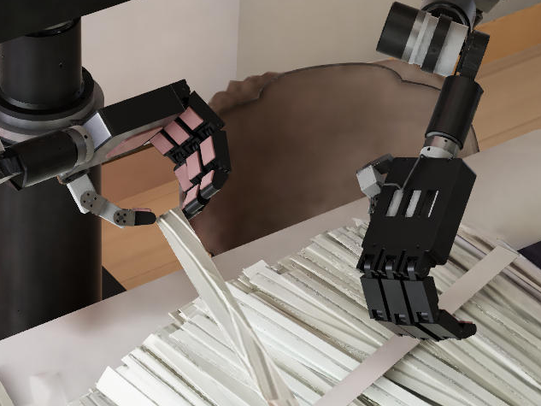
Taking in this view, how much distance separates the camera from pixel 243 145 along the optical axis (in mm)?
3291

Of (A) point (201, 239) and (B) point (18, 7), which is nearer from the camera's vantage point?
(B) point (18, 7)

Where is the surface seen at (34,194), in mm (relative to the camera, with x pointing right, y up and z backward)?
(-329, 12, -2920)

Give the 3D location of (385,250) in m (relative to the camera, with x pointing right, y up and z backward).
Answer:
(0.141, -0.059, -2.583)

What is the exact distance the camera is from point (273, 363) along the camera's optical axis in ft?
7.494

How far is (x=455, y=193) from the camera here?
2.581 metres

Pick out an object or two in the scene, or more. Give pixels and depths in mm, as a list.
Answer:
- long flat strip (336, 397): 2623 mm

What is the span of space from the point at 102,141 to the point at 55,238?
0.536m

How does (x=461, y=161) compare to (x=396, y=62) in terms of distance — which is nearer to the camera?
(x=461, y=161)

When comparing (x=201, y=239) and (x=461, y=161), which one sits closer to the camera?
(x=461, y=161)

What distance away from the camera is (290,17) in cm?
441.0

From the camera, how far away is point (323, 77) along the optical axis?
3.282m

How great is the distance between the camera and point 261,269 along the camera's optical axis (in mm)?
2833

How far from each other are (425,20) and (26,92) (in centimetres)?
56.4

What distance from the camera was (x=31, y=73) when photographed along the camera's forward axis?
2.830m

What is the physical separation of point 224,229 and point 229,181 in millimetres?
81

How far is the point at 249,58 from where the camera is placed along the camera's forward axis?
4.404m

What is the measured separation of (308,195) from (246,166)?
12.0cm
